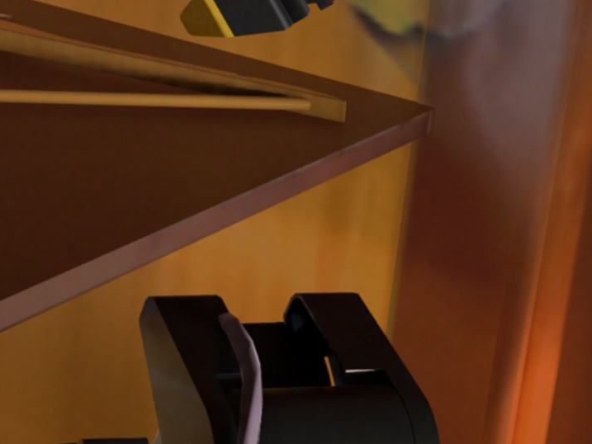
- Find the distance between the surface at <177, 73> and the camera.
- 4.3 feet.
- i need the depth for the brown wooden hanger located at <304, 101>
- 4.2 feet.
- In this picture, how far from the camera is the surface at <183, 96>?
- 4.1 feet.
- please estimate depth for the surface at <78, 95>
- 4.1 feet.
- What depth would a depth sensor at the camera report for the surface at <20, 30>?
- 4.4 feet.
- Does the gap between the lens and the surface at <274, 394> exceed 1 foot? True or false?
- True.
- i need the depth for the surface at <158, 331>
- 2.6 feet.
- Give the depth of the surface at <348, 386> relative to the camera.
- 2.6 feet.
